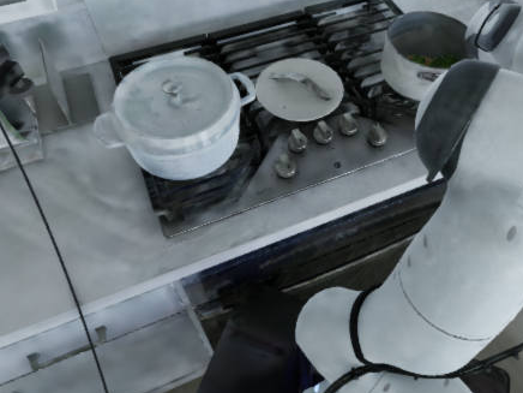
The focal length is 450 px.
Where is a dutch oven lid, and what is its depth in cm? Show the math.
Location: (187, 103)
Endpoints: (110, 112), (239, 97)
Apparent span = sqrt((239 - 110)^2 + (112 - 97)^2) = 130 px
Actual span ≈ 23.3 cm
Distance from the camera = focal length * actual span / apparent span = 450 * 23.3 / 130 = 80.7 cm
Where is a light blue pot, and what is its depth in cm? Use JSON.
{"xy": [194, 161], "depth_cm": 83.4}
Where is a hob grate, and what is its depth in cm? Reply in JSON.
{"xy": [361, 105], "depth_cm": 103.5}
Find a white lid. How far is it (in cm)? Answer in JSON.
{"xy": [284, 84], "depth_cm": 103.8}
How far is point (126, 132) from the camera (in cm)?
79.8
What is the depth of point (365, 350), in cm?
48.3
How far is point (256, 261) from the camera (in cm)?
97.2
